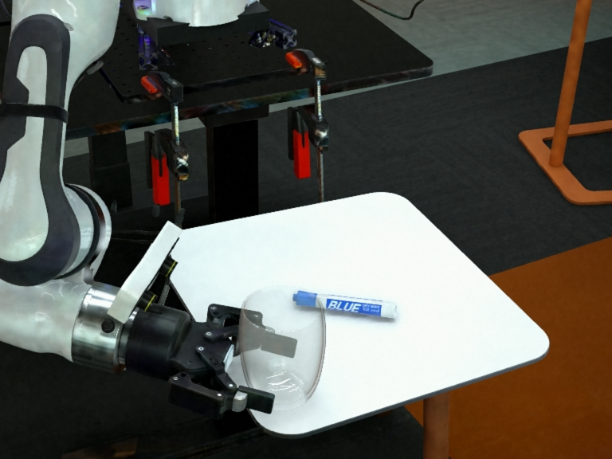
The marker at x=358, y=307 is how far from the camera in cm?
=> 131 cm.
Find the distance between the marker at x=358, y=307 and the clear cup at x=277, y=335. (Unit: cm)
=> 23 cm.
How far away from the viewer does the clear cup at x=277, y=335 sit in cm?
=> 110 cm.
Is pixel x=41, y=163 less than 80 cm out from the lens? Return a boolean.
=> False
Say which is more distant from the camera: pixel x=327, y=323 or pixel x=126, y=421.
=> Pixel x=126, y=421.
